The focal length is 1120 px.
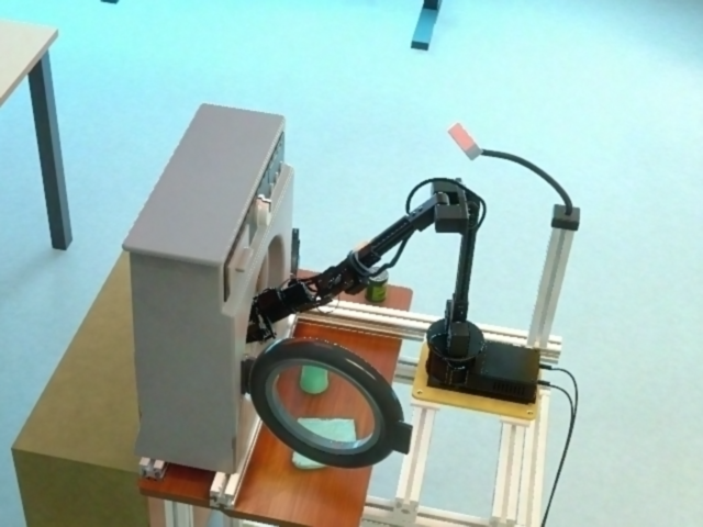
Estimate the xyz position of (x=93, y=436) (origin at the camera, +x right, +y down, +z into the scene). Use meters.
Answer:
(-0.479, 0.322, 2.082)

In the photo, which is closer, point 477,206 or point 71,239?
point 477,206

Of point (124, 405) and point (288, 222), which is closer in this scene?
point (288, 222)

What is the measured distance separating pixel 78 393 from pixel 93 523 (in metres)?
0.250

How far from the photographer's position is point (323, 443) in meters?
1.731

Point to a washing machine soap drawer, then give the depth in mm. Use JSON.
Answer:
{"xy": [240, 256], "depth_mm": 1594}

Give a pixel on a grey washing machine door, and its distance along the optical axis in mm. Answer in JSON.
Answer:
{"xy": [324, 404], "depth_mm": 1682}

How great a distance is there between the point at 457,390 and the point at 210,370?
0.495 meters

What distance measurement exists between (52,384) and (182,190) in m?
0.731

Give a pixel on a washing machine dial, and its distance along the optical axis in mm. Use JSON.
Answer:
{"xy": [261, 212], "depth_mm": 1666}

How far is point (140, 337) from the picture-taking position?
64.24 inches

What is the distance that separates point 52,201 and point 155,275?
1.840m

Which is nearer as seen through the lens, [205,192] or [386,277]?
[205,192]

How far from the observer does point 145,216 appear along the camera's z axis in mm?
1571

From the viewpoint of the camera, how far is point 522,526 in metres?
1.823

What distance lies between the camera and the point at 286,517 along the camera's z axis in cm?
178.5

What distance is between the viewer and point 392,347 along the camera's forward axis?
2098mm

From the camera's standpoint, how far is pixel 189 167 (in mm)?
1669

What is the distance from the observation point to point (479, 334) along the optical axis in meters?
1.932

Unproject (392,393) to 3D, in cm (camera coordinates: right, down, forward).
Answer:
(5.9, 18.7, 160.9)
